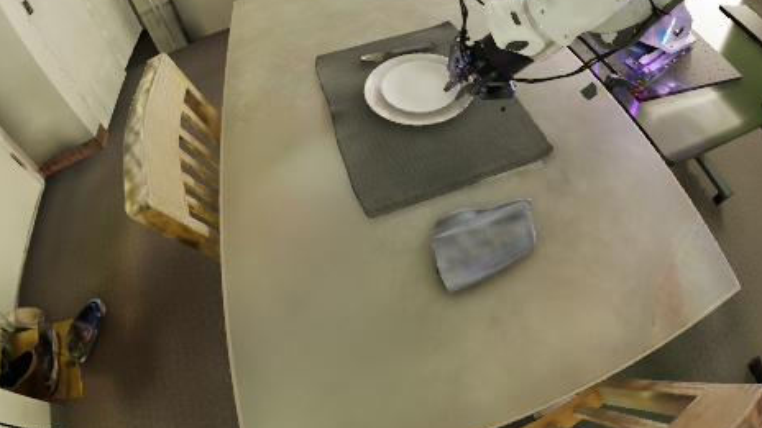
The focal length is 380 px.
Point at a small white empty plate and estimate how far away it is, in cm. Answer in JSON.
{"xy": [422, 76], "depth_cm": 69.3}
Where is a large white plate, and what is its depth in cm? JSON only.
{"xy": [380, 100], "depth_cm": 66.7}
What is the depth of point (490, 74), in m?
0.56
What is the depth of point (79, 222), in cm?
155.4
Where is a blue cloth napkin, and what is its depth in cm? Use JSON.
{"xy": [475, 258], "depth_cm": 45.8}
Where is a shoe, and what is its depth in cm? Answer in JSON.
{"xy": [45, 363], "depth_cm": 104.9}
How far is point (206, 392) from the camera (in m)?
1.08
